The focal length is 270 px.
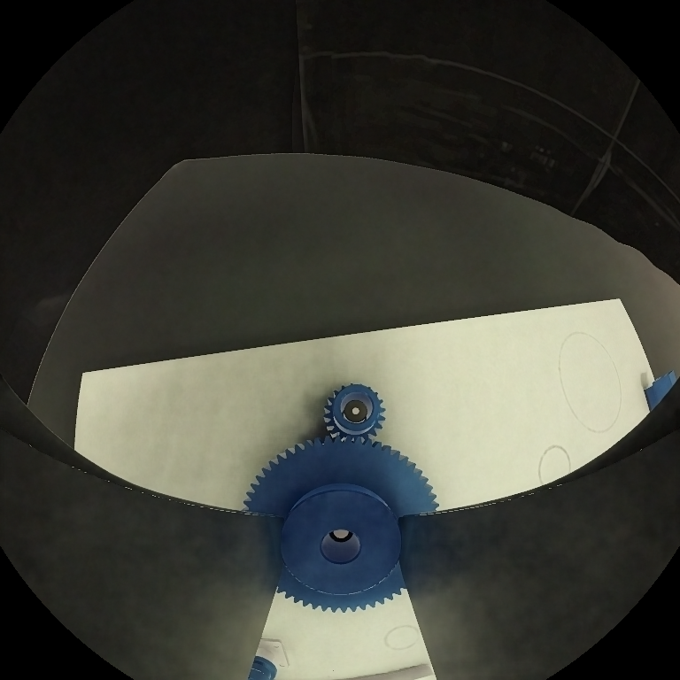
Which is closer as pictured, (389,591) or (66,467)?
(66,467)

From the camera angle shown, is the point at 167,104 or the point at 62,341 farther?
the point at 167,104

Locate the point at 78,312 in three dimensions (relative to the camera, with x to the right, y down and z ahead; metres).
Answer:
(-0.192, -0.020, 0.135)

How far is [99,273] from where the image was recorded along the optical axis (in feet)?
0.495

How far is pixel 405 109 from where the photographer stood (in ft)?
1.323

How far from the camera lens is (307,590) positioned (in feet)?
0.196

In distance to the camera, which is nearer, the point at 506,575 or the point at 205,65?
the point at 506,575

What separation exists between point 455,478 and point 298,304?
108mm

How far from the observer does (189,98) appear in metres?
0.346

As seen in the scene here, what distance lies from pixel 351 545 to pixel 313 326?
96mm

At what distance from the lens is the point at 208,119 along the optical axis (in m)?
0.420

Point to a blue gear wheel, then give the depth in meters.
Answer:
(322, 482), 0.073 meters

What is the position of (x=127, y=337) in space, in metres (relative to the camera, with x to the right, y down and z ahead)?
(-0.126, -0.001, 0.128)

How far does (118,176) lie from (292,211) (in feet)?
1.711

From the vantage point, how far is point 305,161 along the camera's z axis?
198 millimetres

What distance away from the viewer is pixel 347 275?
0.145 metres

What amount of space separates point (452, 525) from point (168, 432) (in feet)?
0.377

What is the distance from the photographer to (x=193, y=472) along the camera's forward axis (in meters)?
0.093
